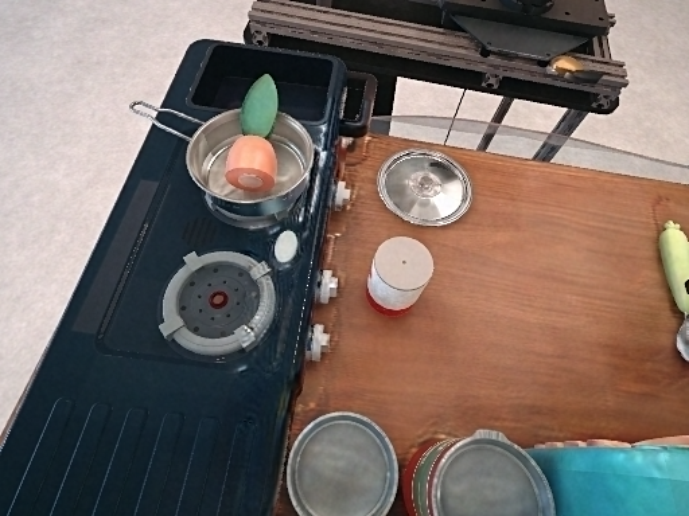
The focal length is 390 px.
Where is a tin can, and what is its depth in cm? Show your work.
Position in the image: (326, 464)
Edge pixels: (287, 463), (396, 463)
Size in pixels = 396 - 287 = 109 px
Real size ~ 6.6 cm
Depth = focal length * real size / size in pixels = 390 * 6.6 / 109 = 23.6 cm
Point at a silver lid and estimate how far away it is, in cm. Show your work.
Position in the image: (440, 194)
Edge pixels: (379, 172), (470, 202)
Size in pixels = sqrt((470 - 379)**2 + (202 - 172)**2) = 96 px
Real size ~ 9.8 cm
Depth = focal length * real size / size in pixels = 390 * 9.8 / 96 = 39.8 cm
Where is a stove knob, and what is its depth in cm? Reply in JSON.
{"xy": [319, 347], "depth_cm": 29.2}
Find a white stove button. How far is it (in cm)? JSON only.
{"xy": [285, 242], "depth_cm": 31.3}
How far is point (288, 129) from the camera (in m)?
0.332
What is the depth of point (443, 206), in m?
0.391
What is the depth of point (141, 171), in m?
0.338
